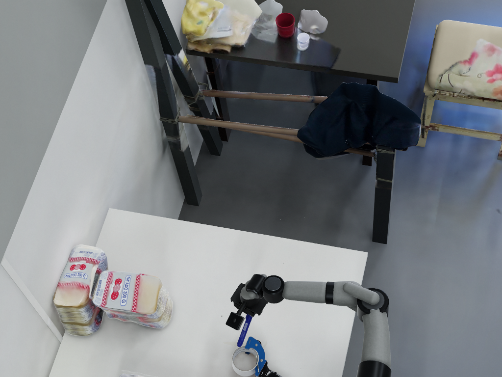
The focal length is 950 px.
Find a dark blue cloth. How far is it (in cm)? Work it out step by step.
Position in the image: (386, 121)
Edges: (305, 124), (414, 112)
Span in the image = √((414 − 305)² + (124 − 112)²) = 110 px
Actual span ≈ 40.3 cm
Distance = focal length × actual span / span in the image = 950 × 40.3 / 110 = 348.0 cm
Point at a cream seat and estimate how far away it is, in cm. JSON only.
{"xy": [468, 77], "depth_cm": 390.9}
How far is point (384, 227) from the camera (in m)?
4.03
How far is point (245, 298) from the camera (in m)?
2.78
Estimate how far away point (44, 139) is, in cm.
273.7
